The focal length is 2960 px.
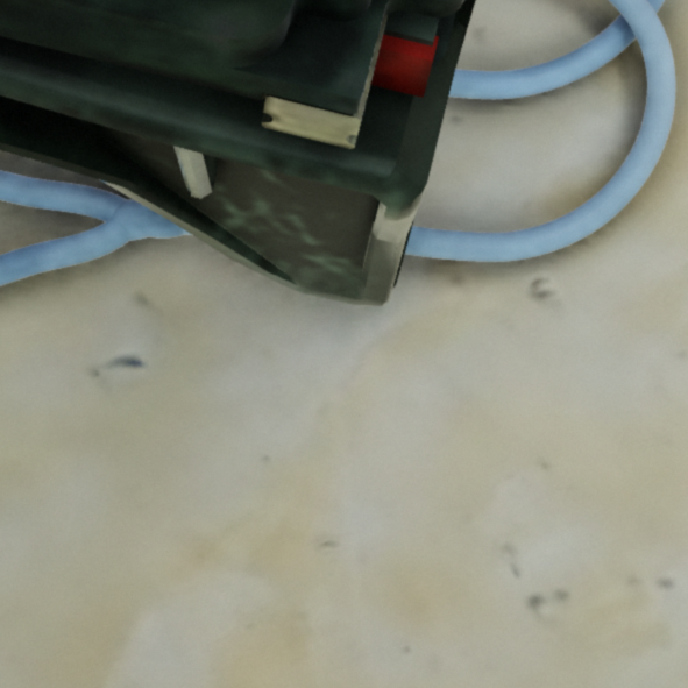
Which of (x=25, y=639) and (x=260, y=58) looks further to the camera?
(x=25, y=639)

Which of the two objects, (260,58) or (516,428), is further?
(516,428)

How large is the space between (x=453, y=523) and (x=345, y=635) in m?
0.020

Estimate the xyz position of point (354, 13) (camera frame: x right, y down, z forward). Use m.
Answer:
(0.001, -0.030, 0.271)

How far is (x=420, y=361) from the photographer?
37.4 cm

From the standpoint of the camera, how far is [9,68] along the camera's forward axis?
11.30 inches

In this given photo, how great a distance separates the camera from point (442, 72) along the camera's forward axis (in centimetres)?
29.2

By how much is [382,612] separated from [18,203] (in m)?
0.069

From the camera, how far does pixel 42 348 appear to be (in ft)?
1.232

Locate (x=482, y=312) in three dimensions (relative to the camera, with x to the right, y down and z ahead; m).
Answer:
(0.018, -0.004, 0.376)

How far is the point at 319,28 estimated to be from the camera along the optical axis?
0.271 m

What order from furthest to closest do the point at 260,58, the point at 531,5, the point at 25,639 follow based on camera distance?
1. the point at 531,5
2. the point at 25,639
3. the point at 260,58

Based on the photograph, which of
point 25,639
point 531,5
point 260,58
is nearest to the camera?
point 260,58

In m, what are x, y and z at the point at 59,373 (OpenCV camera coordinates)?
(-0.036, 0.004, 0.374)

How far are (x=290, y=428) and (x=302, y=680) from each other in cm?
3.3

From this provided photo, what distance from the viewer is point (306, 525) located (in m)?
0.365

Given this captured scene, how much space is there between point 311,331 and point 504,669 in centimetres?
5.1

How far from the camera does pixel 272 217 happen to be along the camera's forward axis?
34.4 cm

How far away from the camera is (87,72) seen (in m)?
0.288

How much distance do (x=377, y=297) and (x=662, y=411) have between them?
0.041 m

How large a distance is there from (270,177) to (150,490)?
52 millimetres

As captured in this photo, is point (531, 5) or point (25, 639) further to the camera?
point (531, 5)

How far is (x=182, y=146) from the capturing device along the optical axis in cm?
28.9
